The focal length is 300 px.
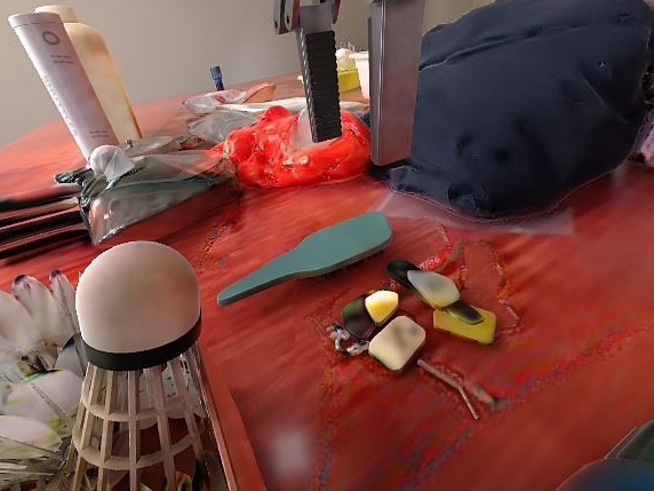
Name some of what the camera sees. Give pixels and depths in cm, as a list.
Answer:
- white tube (66, 76): 46.9 cm
- yellow rectangular block (449, 315): 17.1 cm
- shuttlecock (132, 309): 5.8 cm
- open box (214, 401): 7.3 cm
- small trinket (361, 311): 17.7 cm
- teal paddle-shaped utensil (366, 237): 21.7 cm

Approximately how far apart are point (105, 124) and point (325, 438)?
66.3 cm

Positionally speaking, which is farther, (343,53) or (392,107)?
(343,53)

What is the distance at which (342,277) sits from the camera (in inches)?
8.32

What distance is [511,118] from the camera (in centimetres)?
25.6

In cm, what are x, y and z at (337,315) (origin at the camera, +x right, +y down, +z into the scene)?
(0.5, 4.3, 18.2)

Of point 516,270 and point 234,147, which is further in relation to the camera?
point 234,147

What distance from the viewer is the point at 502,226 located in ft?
0.805

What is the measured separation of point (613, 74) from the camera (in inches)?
10.32

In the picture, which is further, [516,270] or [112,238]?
[112,238]

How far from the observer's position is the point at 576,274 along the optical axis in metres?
0.194

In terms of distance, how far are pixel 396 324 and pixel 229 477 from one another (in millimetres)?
121

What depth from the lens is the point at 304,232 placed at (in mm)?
267

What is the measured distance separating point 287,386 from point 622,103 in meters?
0.347

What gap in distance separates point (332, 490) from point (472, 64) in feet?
1.220

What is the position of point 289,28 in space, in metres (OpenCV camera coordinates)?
(-0.023, -0.130, 0.177)

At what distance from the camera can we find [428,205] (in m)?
0.285

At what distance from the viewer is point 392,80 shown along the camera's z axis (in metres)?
0.137
